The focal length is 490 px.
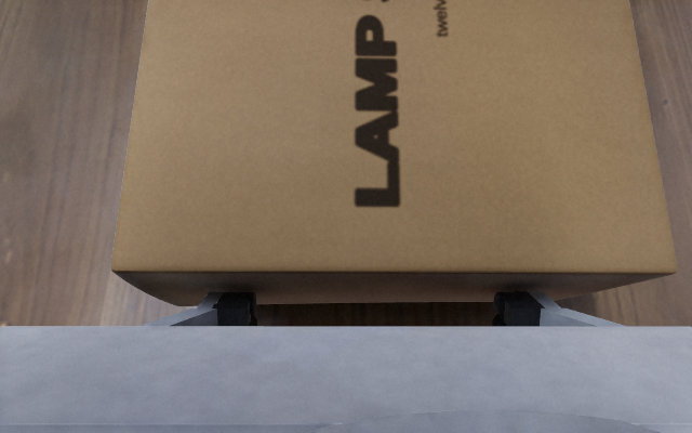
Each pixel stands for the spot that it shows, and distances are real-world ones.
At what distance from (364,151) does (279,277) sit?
0.140 feet

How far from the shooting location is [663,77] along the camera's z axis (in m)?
0.271

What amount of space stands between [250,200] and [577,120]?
3.77 inches

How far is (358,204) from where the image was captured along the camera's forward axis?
134mm

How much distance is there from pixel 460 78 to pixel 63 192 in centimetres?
20.7

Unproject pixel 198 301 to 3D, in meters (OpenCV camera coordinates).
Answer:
(-0.057, 0.033, 0.189)

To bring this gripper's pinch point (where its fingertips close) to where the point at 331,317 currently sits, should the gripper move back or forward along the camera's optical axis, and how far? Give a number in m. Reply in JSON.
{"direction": "forward", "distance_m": 0.064}

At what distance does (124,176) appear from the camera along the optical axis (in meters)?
0.135

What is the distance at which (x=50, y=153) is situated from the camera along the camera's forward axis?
0.844ft

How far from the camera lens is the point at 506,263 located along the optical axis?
0.130m

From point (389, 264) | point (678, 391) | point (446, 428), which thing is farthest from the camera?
point (389, 264)

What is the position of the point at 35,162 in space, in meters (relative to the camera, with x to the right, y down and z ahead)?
(-0.161, -0.028, 0.255)

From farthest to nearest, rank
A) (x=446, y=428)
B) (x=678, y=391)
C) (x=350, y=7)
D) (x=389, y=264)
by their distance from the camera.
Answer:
(x=350, y=7) > (x=389, y=264) > (x=678, y=391) > (x=446, y=428)

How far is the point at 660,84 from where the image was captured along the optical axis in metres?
0.269

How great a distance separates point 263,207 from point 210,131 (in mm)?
27

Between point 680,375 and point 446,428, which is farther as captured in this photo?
point 680,375

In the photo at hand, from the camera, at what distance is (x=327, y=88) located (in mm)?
143

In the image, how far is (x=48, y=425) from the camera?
0.075 metres

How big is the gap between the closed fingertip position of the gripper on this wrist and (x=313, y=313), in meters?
0.070

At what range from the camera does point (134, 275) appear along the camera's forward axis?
13.3 centimetres

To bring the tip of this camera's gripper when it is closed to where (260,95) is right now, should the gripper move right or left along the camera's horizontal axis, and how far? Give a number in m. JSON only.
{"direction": "left", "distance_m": 0.034}

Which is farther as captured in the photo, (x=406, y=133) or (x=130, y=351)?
(x=406, y=133)

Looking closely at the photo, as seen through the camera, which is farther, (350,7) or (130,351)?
(350,7)

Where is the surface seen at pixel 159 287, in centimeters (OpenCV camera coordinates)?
(-5.8, 2.2, 15.3)

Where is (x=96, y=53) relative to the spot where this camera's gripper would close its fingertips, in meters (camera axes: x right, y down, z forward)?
(-0.150, -0.124, 0.115)

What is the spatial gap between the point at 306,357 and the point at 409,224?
52 millimetres

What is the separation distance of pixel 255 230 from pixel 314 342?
0.042m
